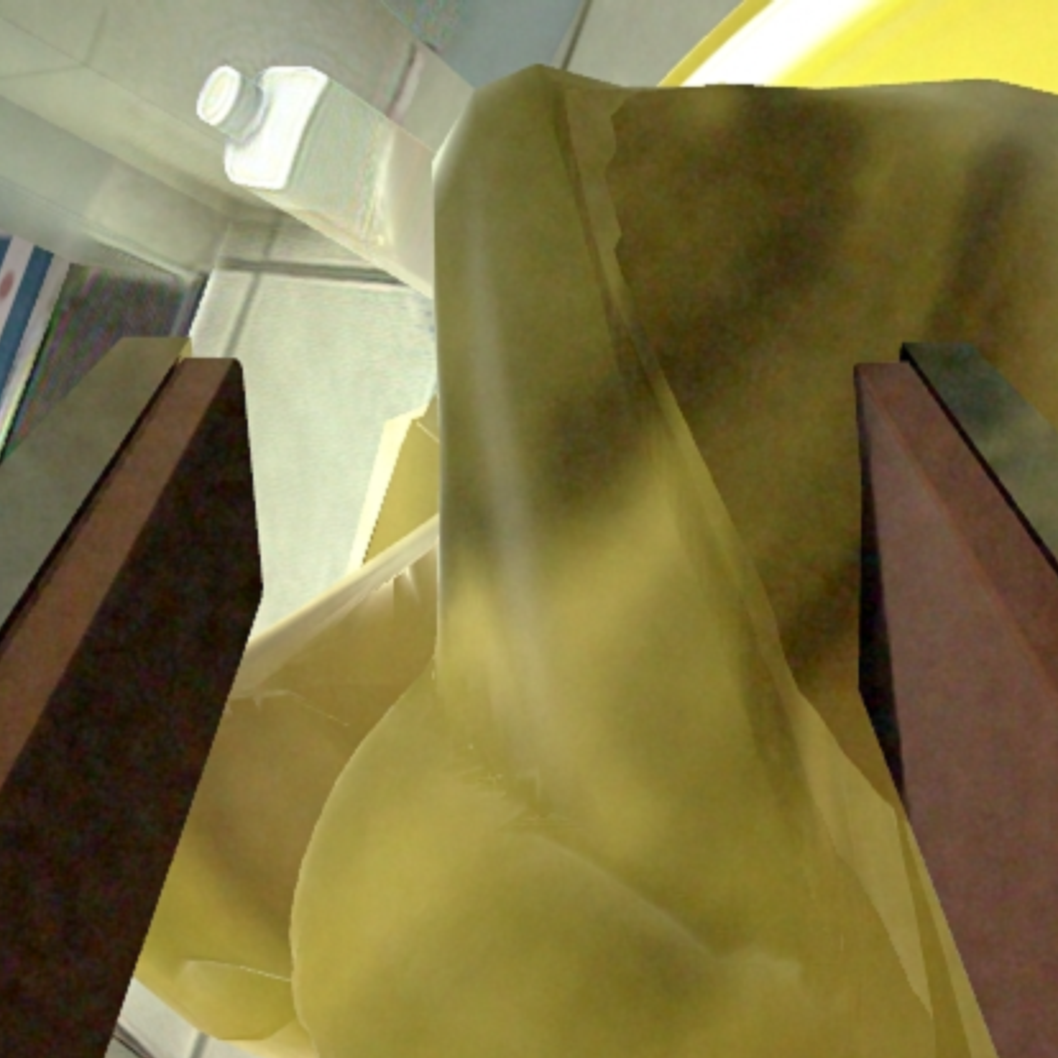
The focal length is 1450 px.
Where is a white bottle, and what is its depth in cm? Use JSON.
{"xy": [307, 123], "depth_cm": 85.1}
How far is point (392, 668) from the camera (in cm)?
9.4
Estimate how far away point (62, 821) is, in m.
0.05
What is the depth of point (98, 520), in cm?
6.0
